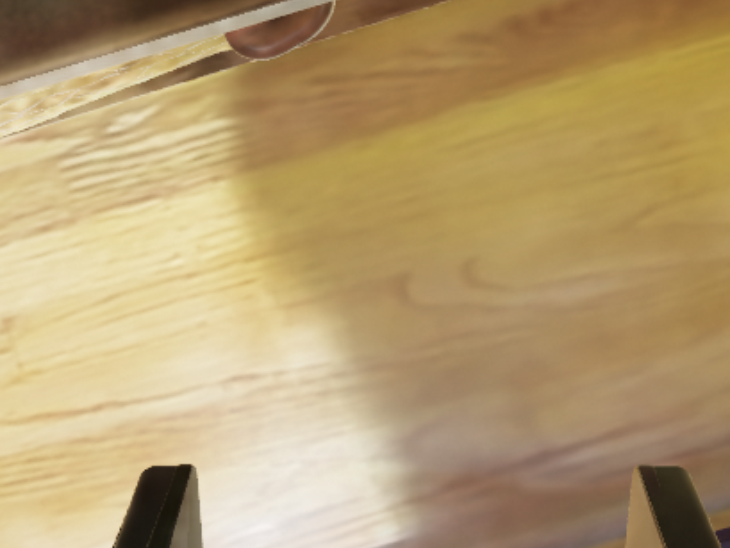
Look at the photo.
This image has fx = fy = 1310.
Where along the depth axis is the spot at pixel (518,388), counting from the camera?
0.960 metres.
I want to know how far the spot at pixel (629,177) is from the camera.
0.928 metres.
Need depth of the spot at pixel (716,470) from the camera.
0.955 metres.
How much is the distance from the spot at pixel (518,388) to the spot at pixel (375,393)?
0.106 metres.
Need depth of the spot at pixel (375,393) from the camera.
0.971 metres.
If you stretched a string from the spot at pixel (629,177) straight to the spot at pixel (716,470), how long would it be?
0.227 metres.
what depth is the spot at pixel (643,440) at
0.957 metres.
